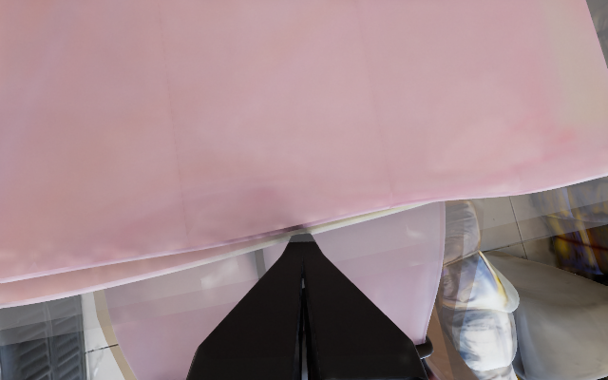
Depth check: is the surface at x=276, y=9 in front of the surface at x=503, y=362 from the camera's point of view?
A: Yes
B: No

A

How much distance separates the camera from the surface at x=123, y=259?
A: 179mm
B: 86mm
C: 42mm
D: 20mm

B

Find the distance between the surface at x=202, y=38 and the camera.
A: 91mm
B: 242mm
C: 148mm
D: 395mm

A

